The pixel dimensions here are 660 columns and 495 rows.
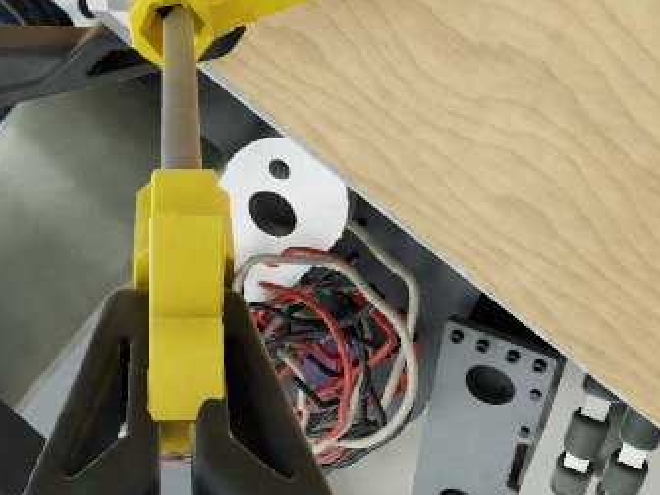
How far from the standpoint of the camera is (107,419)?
8.5 cm

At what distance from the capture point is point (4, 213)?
0.469m

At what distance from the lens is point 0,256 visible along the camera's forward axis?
47.1cm

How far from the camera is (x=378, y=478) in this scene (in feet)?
2.949

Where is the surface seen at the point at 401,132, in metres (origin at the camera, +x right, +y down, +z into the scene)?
(0.016, -0.026, 0.235)

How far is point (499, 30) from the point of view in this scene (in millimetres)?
211

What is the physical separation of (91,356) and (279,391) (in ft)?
0.053

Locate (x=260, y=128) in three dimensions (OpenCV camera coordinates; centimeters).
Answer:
(-3.8, -6.5, 55.2)

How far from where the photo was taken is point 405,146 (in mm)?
237

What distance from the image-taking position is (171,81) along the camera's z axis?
0.402 ft

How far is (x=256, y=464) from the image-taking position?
0.073 m

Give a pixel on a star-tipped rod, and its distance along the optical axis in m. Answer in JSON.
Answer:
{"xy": [185, 307], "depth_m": 0.083}
